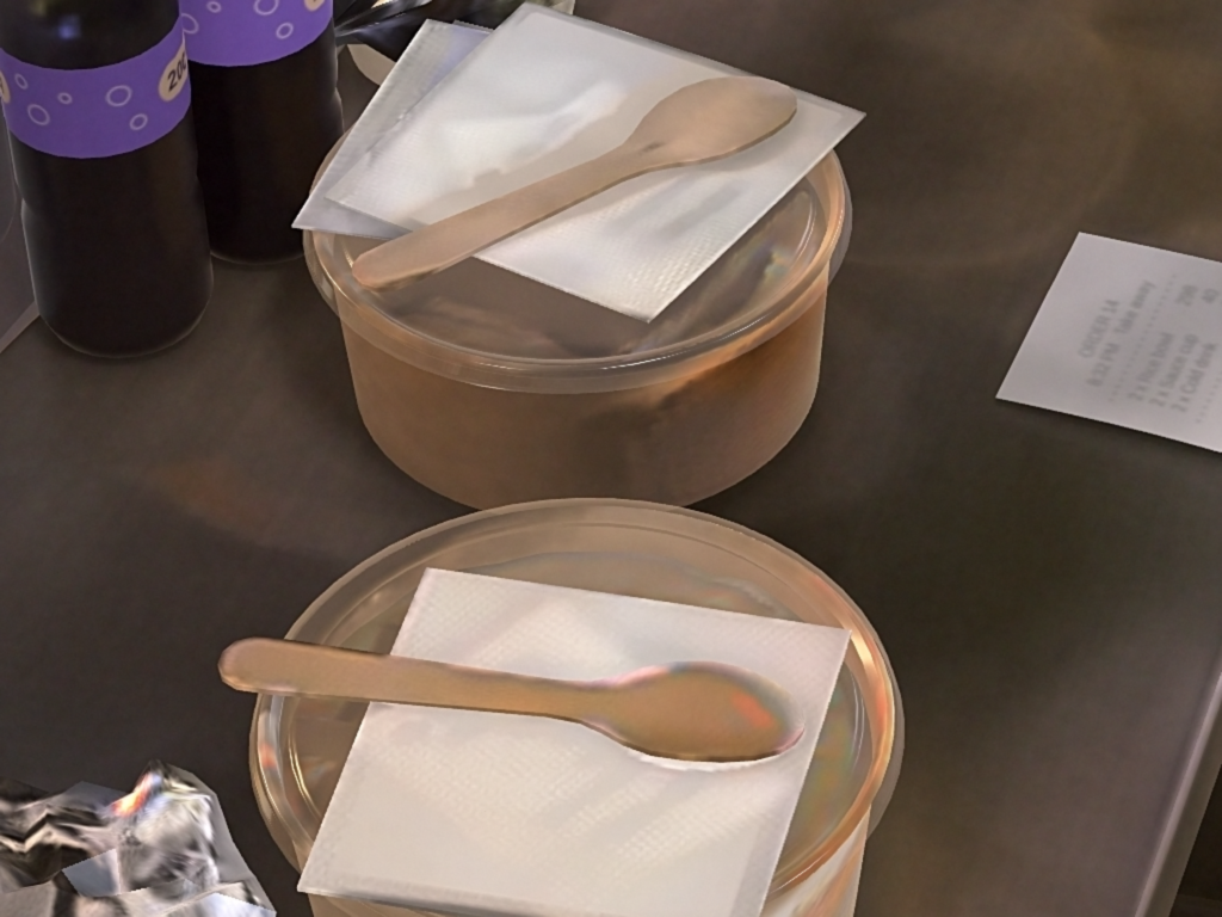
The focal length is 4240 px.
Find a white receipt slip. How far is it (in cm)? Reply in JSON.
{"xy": [1115, 331], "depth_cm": 114.6}
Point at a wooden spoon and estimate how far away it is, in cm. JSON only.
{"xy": [718, 705], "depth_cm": 95.6}
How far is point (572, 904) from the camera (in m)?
0.913
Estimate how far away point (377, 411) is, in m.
1.112
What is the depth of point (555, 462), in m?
1.084
